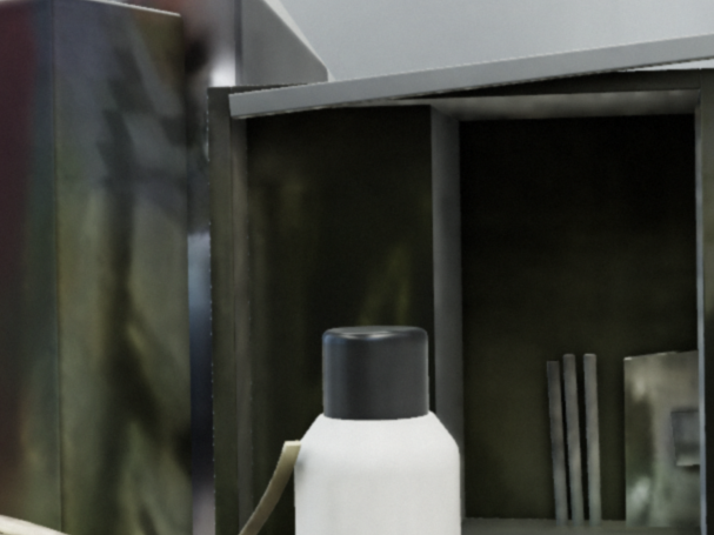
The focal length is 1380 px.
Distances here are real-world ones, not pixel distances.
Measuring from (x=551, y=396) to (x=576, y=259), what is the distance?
97 millimetres

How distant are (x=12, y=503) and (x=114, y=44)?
29.5 cm

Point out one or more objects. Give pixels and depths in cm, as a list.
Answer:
- flask [353,493]: 61.2 cm

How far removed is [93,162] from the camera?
2.846 ft

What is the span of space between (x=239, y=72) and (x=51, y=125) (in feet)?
0.466

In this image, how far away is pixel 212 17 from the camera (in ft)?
3.025

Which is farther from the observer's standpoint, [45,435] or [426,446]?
[45,435]

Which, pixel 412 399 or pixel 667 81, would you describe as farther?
pixel 667 81

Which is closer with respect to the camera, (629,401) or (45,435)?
(45,435)

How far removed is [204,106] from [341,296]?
16.9 cm

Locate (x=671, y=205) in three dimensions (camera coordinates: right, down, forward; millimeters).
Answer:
(214, -42, 932)

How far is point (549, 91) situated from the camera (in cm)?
80.0

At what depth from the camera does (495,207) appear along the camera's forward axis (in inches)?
37.73

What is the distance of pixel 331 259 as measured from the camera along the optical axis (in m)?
0.861

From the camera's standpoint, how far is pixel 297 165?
34.05 inches

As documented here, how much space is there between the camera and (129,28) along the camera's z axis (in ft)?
2.929

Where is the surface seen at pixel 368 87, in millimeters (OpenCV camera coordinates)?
(7, -106, 814)

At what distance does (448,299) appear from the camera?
0.906 m
